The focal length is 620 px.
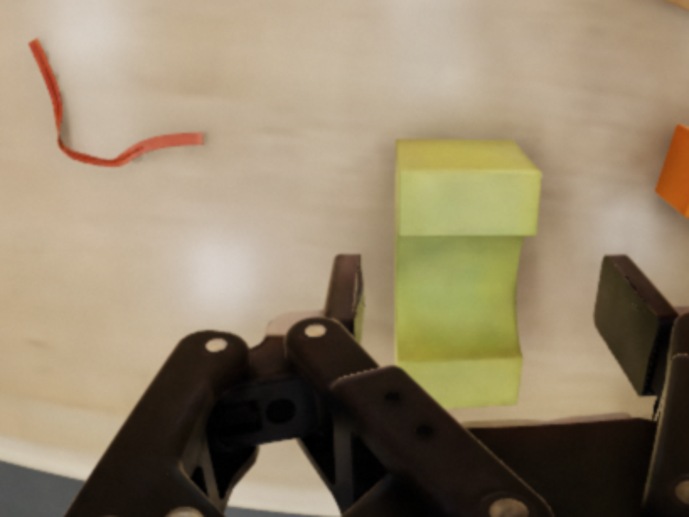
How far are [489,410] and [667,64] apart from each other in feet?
0.47

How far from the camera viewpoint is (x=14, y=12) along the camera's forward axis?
179 mm

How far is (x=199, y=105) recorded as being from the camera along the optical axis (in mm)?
189

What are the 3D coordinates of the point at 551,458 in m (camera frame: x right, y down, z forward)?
(0.030, 0.030, 0.086)

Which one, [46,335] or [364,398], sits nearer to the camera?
[364,398]

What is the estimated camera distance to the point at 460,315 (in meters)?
0.19

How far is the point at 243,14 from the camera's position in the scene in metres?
0.18

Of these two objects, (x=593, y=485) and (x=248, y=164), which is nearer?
(x=593, y=485)

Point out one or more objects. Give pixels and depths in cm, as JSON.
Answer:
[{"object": "red string", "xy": [54, 96], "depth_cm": 18.8}, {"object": "yellow block", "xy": [437, 309], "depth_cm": 18.9}]

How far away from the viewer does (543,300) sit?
8.33 inches

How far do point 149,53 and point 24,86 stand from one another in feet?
0.16

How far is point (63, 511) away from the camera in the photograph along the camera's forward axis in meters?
1.70

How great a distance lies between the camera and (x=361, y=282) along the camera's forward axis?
14.3 centimetres

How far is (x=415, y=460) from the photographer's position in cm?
7.9

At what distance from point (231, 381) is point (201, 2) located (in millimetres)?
122

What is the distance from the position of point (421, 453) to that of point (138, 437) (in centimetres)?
4.2

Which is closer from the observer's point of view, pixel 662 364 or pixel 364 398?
pixel 364 398

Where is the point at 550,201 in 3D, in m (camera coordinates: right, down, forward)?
(0.067, -0.018, 0.196)
